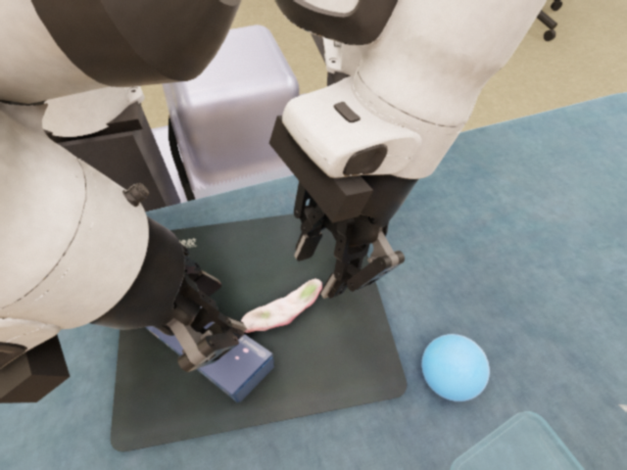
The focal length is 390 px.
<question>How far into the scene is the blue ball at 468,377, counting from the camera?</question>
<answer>36.0 centimeters</answer>
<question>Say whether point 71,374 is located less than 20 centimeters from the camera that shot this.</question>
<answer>No</answer>
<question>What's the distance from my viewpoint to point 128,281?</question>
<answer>20.9 centimeters</answer>
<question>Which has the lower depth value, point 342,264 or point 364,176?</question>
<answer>Point 364,176</answer>
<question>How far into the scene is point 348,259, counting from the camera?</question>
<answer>36.8 centimeters</answer>
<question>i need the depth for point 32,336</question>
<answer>20.1 centimeters</answer>
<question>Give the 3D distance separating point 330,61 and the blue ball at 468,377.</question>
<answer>56.3 centimeters</answer>
